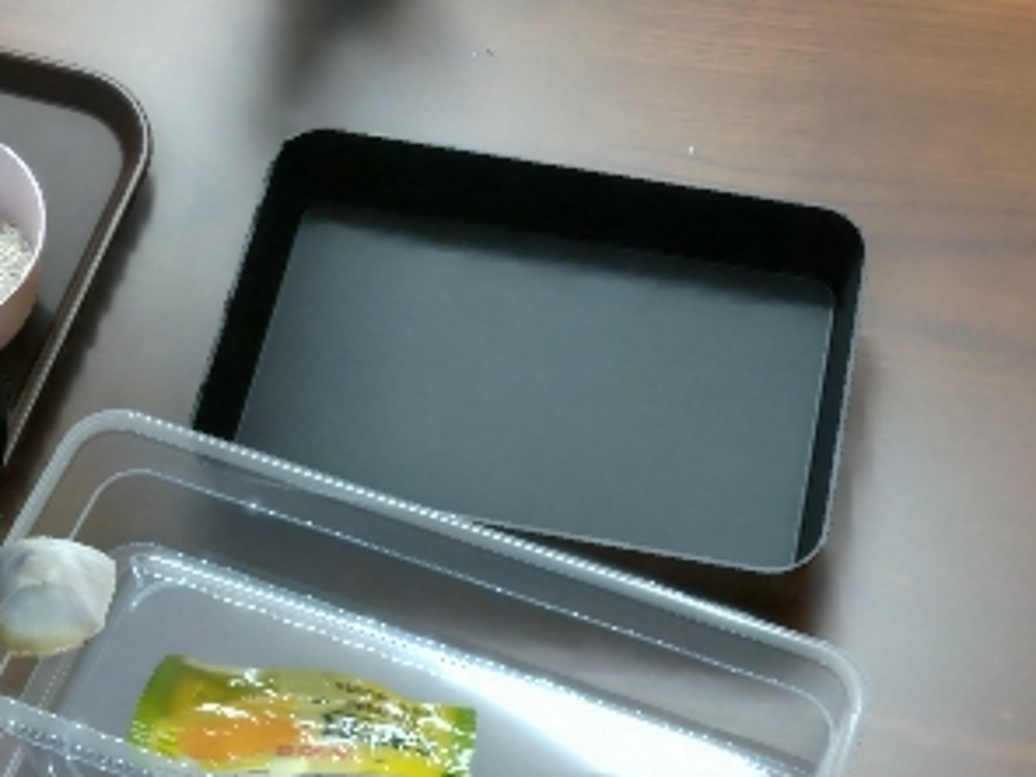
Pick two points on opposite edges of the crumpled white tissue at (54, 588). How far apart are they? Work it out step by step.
Actual span ≈ 4.0 cm
Endpoints: (54, 539), (54, 653)
Span in the image = 653 − 539 = 114 px
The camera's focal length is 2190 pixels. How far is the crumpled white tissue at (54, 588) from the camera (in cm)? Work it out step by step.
Distance = focal length × actual span ÷ span in the image = 2190 × 4.0 ÷ 114 = 76.8 cm
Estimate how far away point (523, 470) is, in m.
0.94
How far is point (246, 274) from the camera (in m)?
0.95
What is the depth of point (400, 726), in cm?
87.3
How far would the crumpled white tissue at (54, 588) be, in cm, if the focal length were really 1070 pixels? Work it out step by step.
Distance = focal length × actual span ÷ span in the image = 1070 × 4.0 ÷ 114 = 37.5 cm
